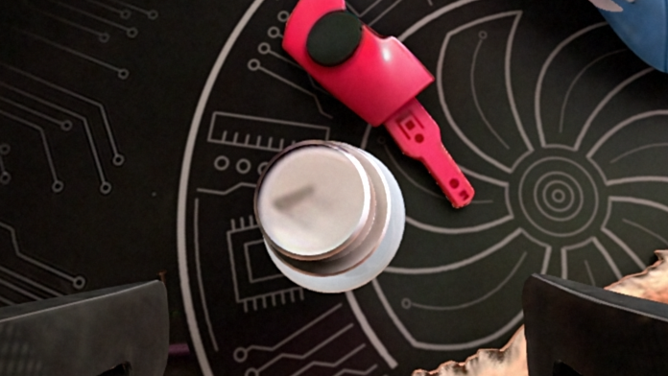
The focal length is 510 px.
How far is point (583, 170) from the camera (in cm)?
17.1
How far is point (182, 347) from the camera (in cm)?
15.8
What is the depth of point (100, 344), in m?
0.063
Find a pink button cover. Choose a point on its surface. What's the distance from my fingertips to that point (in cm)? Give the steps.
Where the fingertips would meet: pixel (345, 312), depth ≈ 8.5 cm
Pink button cover: pixel (350, 67), depth ≈ 16.8 cm
Ahead = object depth − fingertip depth = 16.8 − 8.5 = 8.3 cm
Right of the fingertips ≈ -0.1 cm
Down from the fingertips ≈ -4.9 cm
Total distance = √(ahead² + right² + down²) = √(8.3² + (-0.1)² + (-4.9)²) = 9.6 cm
